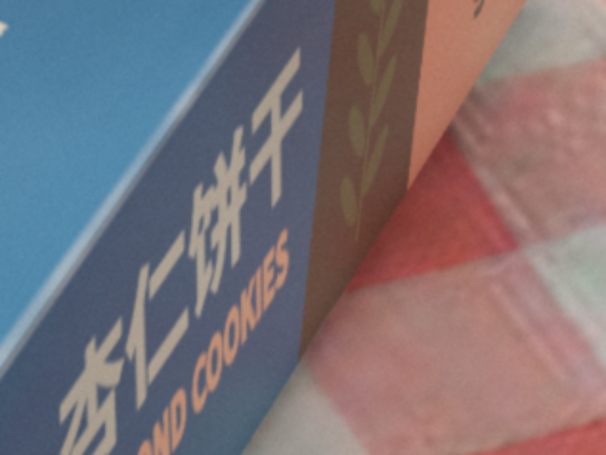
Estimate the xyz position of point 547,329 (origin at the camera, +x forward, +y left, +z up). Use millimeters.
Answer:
(456, -28, -12)

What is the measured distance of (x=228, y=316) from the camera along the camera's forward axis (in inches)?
16.50

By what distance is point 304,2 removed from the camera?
418 millimetres

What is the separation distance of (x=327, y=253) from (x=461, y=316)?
0.067 feet

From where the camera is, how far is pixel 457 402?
44.6cm

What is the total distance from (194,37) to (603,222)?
8.9 centimetres

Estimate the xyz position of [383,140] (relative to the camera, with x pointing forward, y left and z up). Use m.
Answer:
(0.458, -0.009, 0.010)

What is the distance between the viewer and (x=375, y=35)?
44.5cm

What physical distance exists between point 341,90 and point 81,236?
0.231 feet

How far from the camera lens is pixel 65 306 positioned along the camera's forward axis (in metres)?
0.371

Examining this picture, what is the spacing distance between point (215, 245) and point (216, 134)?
0.014m

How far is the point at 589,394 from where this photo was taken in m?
0.447

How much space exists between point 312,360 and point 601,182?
0.159 ft

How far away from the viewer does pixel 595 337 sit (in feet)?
1.494

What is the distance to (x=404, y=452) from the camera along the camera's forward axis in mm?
440

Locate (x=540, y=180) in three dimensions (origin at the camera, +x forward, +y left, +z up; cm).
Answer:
(47.8, -2.9, 0.6)

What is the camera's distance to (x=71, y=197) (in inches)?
14.90
